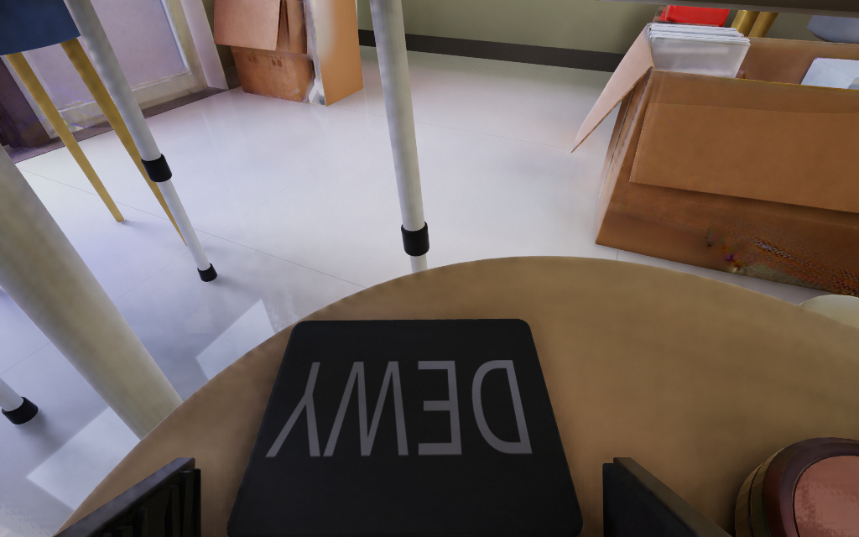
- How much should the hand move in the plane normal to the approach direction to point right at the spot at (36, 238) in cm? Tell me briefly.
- Translate 13.3 cm to the left and 6.4 cm up.
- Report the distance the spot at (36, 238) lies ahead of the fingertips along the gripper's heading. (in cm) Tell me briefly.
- 5.2 cm along the approach axis.
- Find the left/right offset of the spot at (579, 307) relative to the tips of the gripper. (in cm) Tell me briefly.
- Probably 6.2 cm to the right.
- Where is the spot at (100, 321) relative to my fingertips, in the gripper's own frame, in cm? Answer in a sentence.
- It's 13.1 cm to the left, 3.3 cm up and 7.8 cm forward in the gripper's frame.
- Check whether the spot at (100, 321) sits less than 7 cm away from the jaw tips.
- no
